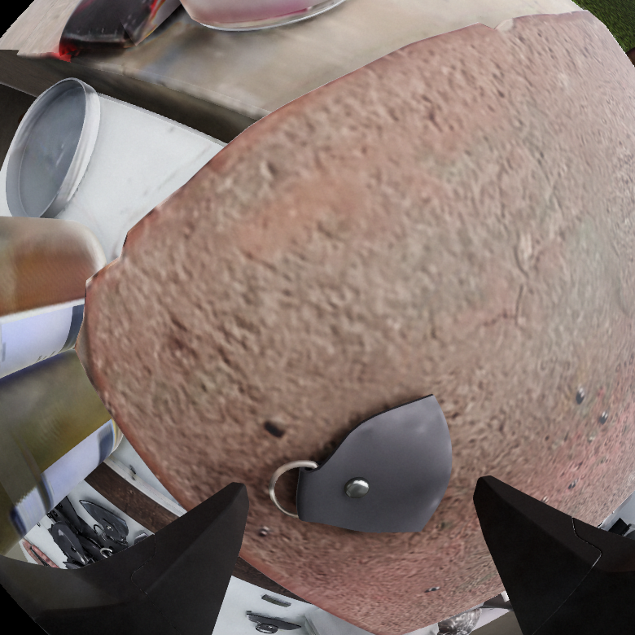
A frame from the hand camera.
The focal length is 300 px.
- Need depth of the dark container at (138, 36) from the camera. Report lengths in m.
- I'd say 0.10 m.
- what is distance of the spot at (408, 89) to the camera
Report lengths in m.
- 0.07 m or so.
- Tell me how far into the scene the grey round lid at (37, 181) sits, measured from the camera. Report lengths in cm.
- Maybe 14 cm.
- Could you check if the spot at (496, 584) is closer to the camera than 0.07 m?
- no
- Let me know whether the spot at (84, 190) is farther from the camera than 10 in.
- no
